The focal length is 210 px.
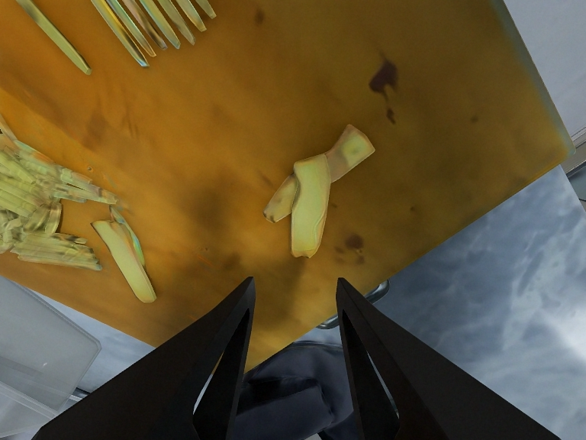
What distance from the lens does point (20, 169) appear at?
0.415 feet

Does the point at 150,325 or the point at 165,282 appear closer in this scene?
the point at 165,282

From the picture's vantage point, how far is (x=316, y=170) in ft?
0.40

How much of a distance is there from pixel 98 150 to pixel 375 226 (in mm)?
184

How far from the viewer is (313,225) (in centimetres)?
14.2

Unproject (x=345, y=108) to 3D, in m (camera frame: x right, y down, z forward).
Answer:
(0.028, -0.061, 0.114)

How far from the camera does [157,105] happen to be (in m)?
0.12

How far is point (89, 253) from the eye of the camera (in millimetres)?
161

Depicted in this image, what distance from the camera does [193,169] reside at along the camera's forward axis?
13.1cm

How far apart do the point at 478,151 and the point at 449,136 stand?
0.02m

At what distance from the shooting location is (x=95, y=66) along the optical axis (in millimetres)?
108

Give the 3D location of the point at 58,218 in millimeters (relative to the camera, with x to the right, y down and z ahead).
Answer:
(-163, -1, 146)

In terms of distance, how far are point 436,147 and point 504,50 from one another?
48 mm

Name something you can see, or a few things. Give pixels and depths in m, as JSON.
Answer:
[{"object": "yellow food slice", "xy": [314, 192], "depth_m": 0.130}, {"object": "cut vegetable strip", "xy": [169, 33], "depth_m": 0.099}]

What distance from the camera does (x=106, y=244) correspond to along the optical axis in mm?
156

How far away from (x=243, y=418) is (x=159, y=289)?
0.15 metres

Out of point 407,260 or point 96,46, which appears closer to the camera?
point 96,46

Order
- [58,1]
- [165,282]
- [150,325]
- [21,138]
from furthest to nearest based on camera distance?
[150,325]
[165,282]
[21,138]
[58,1]
